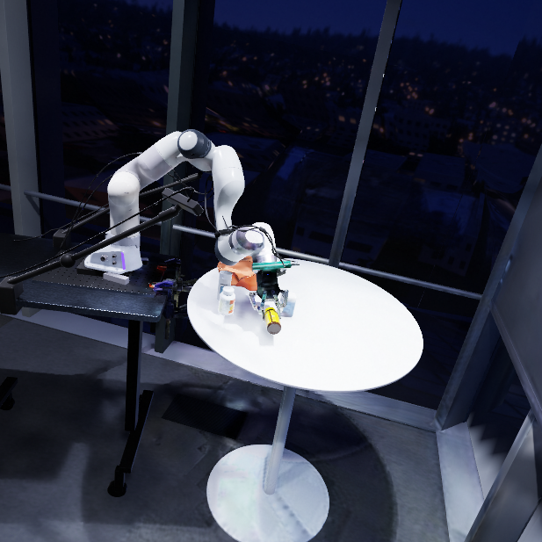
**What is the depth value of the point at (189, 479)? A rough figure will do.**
Around 2.3m.

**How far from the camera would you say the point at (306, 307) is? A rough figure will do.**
Roughly 1.8m.

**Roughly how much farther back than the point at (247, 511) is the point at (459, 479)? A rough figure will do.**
The gap is 0.4m.

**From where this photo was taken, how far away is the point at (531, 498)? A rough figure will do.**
It's roughly 1.9m from the lens.

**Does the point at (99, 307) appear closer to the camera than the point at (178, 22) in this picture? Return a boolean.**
True

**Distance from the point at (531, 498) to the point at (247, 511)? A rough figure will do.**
The distance is about 1.2m.

